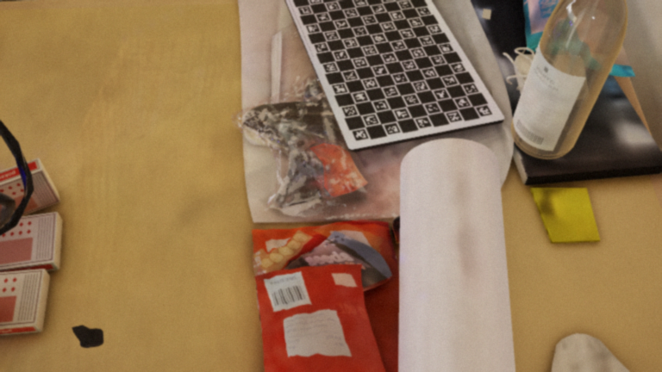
1. Need depth of the white paper towel roll at x=459, y=187 from the camera.
The white paper towel roll at x=459, y=187 has a depth from the camera of 706mm.
2. Which one is farther, camera-wise: the clear plastic bag at x=331, y=170 or the clear plastic bottle at x=573, y=42?
As for the clear plastic bag at x=331, y=170 and the clear plastic bottle at x=573, y=42, the farther away is the clear plastic bag.
3. What's the distance from my viewpoint to pixel x=438, y=155?
Pixel x=438, y=155 lies at roughly 732mm from the camera.
